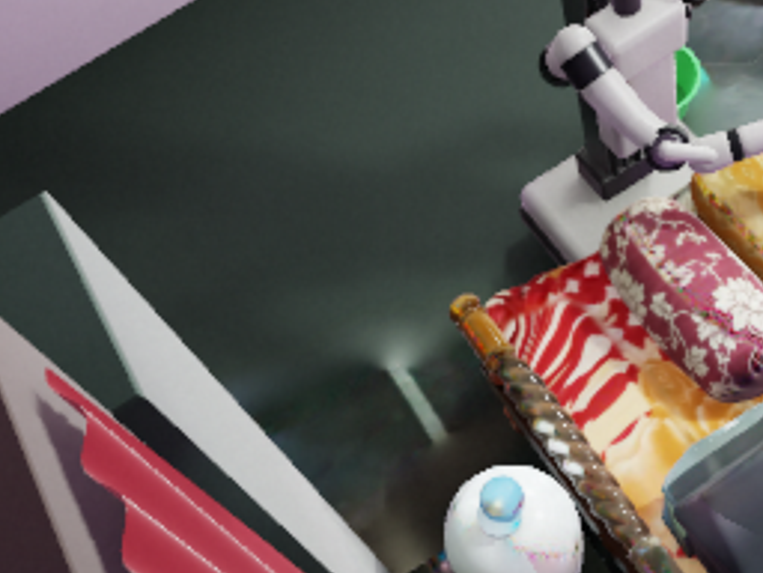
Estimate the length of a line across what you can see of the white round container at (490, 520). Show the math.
Physical size ≈ 26.1 cm
Edge pixels: (444, 540), (581, 540)
Apparent size = 581 - 444 = 137 px
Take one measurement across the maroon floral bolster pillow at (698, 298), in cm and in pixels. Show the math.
Physical size ≈ 23.6 cm
Edge pixels: (656, 341), (738, 258)
Apparent size = sqrt((738 - 656)^2 + (341 - 258)^2) = 117 px
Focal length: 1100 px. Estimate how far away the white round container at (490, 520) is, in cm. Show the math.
Depth = focal length * physical size / apparent size = 1100 * 26.1 / 137 = 209.6 cm
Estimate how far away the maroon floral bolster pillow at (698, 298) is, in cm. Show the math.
Depth = focal length * physical size / apparent size = 1100 * 23.6 / 117 = 221.9 cm
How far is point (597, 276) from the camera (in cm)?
246.1
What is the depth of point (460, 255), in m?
3.087
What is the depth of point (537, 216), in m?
2.873
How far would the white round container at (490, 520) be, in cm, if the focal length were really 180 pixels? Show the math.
Depth = focal length * physical size / apparent size = 180 * 26.1 / 137 = 34.3 cm
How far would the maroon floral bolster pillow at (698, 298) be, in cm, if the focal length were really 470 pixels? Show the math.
Depth = focal length * physical size / apparent size = 470 * 23.6 / 117 = 94.8 cm
